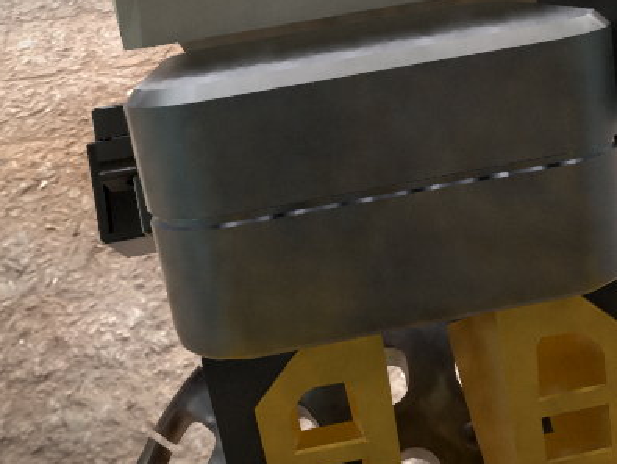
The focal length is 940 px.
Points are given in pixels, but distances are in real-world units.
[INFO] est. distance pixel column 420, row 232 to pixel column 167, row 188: 0.02 m
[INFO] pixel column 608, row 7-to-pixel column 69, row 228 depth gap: 0.47 m
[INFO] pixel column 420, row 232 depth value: 0.08 m
